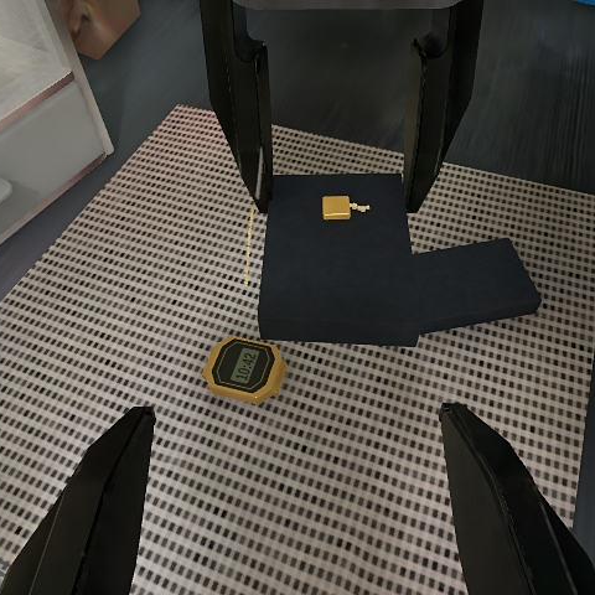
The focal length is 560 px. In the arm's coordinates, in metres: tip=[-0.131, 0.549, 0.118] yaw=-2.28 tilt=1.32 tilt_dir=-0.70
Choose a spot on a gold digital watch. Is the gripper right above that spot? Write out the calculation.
Gold digital watch: at (232, 356)
Where the gripper would land: (315, 539)
Offset right in the image ≈ -0.040 m
Offset up in the image ≈ 0.086 m
Image right, in the arm's axes = (cos(yaw), sin(yaw)) = (cos(-2.28), sin(-2.28)) = (-0.651, -0.759)
Image up, in the arm's axes = (-sin(yaw), cos(yaw)) = (0.759, -0.651)
Move = offset right · image right + offset up · image up = -0.040 · (-0.651, -0.759) + 0.086 · (0.759, -0.651) = (0.091, -0.026) m
Goal = tip + move = (-0.131, 0.549) + (0.091, -0.026) = (-0.040, 0.523) m
Distance to move = √(0.091² + (-0.026)²) = 0.095 m
Lined up (within 0.02 m)? 0.095 ≥ 0.02, so no
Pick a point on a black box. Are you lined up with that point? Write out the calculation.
Black box: at (351, 257)
Where the gripper would land: (315, 539)
Offset right in the image ≈ 0.015 m
Offset up in the image ≈ 0.055 m
Image right, in the arm's axes = (cos(yaw), sin(yaw)) = (cos(-2.28), sin(-2.28)) = (-0.651, -0.759)
Image up, in the arm's axes = (-sin(yaw), cos(yaw)) = (0.759, -0.651)
Move = offset right · image right + offset up · image up = 0.015 · (-0.651, -0.759) + 0.055 · (0.759, -0.651) = (0.032, -0.047) m
Goal = tip + move = (-0.131, 0.549) + (0.032, -0.047) = (-0.099, 0.502) m
Distance to move = √(0.032² + (-0.047)²) = 0.057 m
Lined up (within 0.02 m)? 0.057 ≥ 0.02, so no
